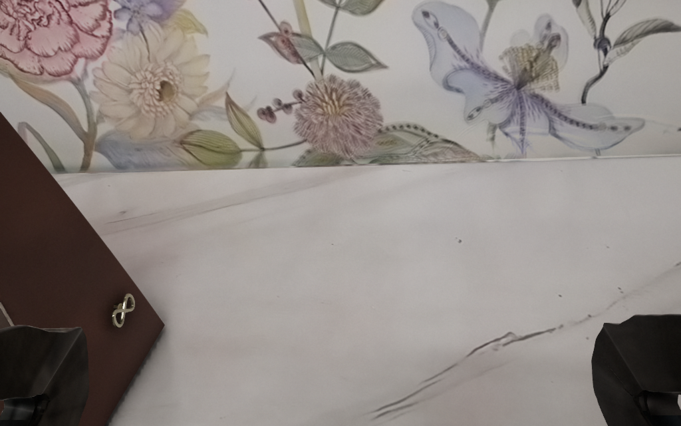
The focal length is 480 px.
Measured from the camera, the farther of the surface at (537, 127) and the surface at (643, 375) is the surface at (537, 127).
The distance from the camera to the surface at (183, 219) is 41.3 cm.
Between the surface at (388, 349) and the surface at (377, 73), the more distant from the lens is the surface at (377, 73).
The camera sees the surface at (466, 96) at a depth of 47.2 cm.
Relative to the camera, the surface at (656, 181) sits at a depth of 39.8 cm.
The surface at (656, 181) lies at a distance from the surface at (377, 73) of about 26.0 cm.
From the surface at (643, 375) to the surface at (466, 96) it is 42.8 cm.
